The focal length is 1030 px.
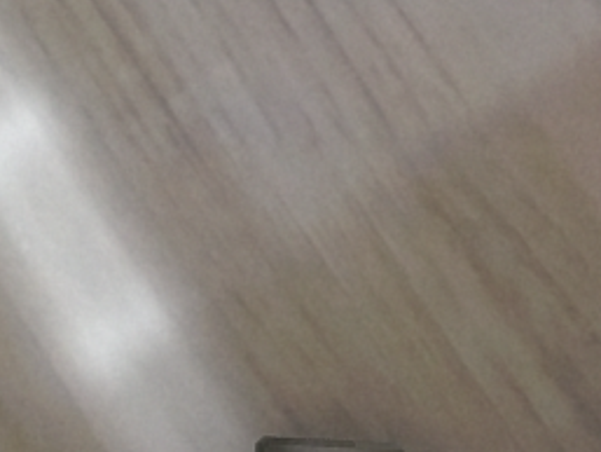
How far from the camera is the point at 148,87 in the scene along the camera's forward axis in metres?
0.17

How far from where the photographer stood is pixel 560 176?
17.3cm

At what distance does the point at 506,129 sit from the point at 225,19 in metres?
0.05

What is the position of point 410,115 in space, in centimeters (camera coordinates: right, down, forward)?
(1.8, -1.8, 17.2)

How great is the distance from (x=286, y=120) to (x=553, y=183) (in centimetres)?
4.6

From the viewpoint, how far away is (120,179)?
0.553 ft

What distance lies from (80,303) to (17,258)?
1.3 centimetres

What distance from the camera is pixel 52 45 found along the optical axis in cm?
17.0

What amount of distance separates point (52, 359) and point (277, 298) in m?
0.04

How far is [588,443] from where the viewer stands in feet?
0.56

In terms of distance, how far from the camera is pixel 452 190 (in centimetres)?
17.2

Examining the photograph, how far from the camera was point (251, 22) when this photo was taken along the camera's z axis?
0.17 m

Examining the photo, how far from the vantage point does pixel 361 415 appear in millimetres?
168

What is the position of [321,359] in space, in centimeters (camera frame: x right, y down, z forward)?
(0.3, 2.1, 16.8)

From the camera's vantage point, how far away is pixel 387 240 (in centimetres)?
17.0

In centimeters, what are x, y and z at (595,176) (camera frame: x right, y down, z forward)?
(4.9, -0.8, 17.3)
